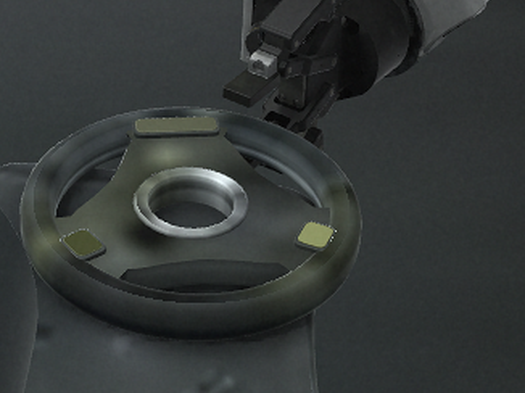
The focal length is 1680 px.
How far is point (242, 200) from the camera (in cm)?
103.8
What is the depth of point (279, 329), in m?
0.98
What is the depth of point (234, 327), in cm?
95.7
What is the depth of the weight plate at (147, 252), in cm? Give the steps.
Actual span ≈ 20.5 cm
Edges: (21, 213), (360, 234)
Span in pixels = √((360 - 21)² + (234 - 213)²) = 340 px
Distance = focal length · actual span / span in pixels = 1680 · 20.5 / 340 = 101.3 cm
